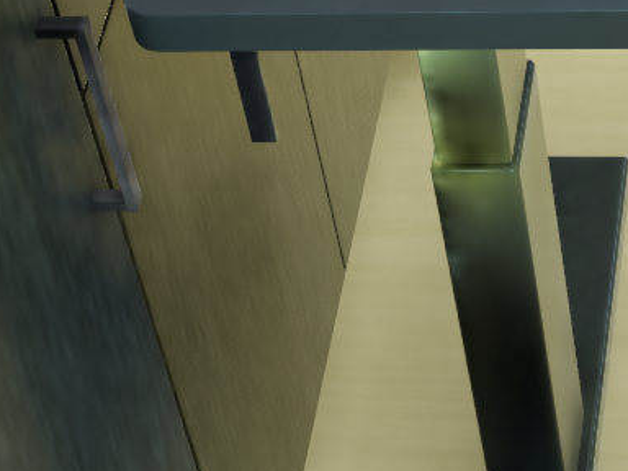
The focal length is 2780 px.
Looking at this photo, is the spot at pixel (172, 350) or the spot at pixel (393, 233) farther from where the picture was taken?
the spot at pixel (393, 233)
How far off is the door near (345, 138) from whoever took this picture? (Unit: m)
2.15 m
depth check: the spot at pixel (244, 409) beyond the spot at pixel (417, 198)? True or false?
false
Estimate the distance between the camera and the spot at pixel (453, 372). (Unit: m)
2.20 m
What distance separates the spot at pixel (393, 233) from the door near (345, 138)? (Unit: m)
0.19 m
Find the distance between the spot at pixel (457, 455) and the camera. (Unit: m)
2.15 m
